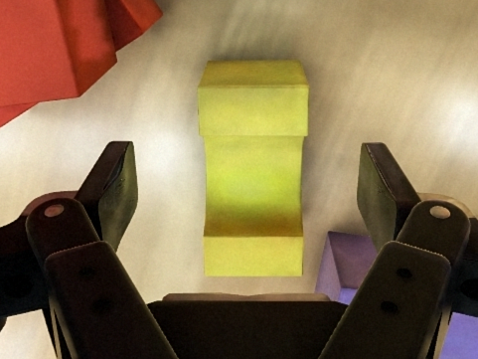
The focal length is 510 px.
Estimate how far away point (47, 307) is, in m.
0.11
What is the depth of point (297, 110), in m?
0.17
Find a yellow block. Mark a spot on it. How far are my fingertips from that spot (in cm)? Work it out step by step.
Where the fingertips would meet: pixel (247, 160), depth ≈ 16.5 cm
Yellow block: pixel (251, 122), depth ≈ 17.3 cm
Ahead = object depth - fingertip depth = 17.3 - 16.5 = 0.8 cm
Right of the fingertips ≈ 0.2 cm
Down from the fingertips ≈ -1.2 cm
Distance = √(ahead² + right² + down²) = √(0.8² + 0.2² + (-1.2)²) = 1.5 cm
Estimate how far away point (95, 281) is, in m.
0.08
